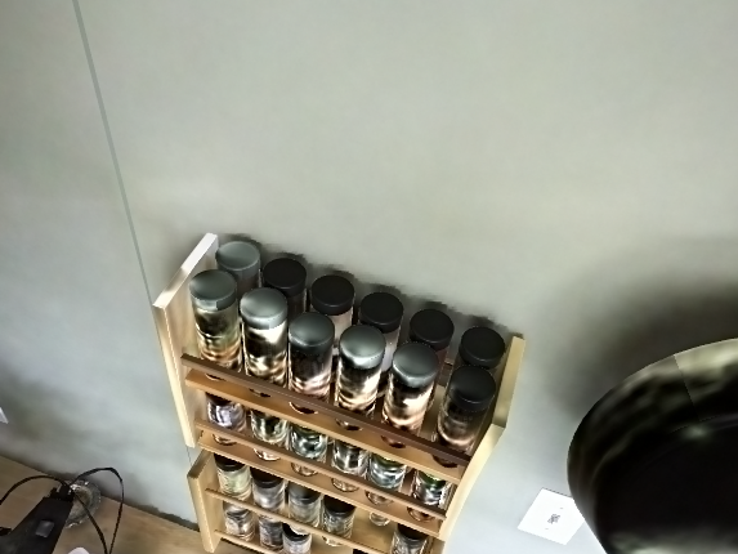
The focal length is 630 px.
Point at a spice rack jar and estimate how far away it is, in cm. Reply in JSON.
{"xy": [469, 412], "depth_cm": 53.6}
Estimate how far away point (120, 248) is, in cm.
67.5
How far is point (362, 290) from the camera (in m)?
0.62
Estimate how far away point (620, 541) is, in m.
0.48
